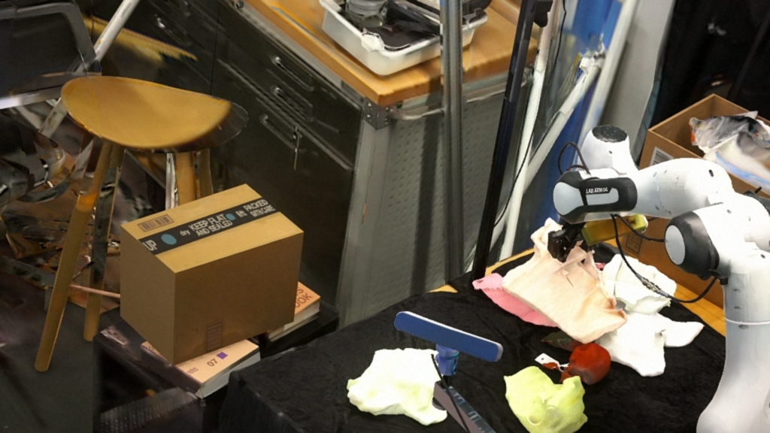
Tell me how far it is between the yellow-green cloth at x=535, y=412 and the pale cloth at x=540, y=286. (Unit: feet)
1.0 feet

Give your best guess for how wide the brown cardboard box at x=241, y=263 is. (Unit: feet)
1.4 feet

How far does the yellow-green cloth at x=535, y=412 lie from the point of view of this shot? (Unit: feet)
11.8 feet

What's the camera depth reading for the stool at x=159, y=129? (Unit: feet)
14.8 feet

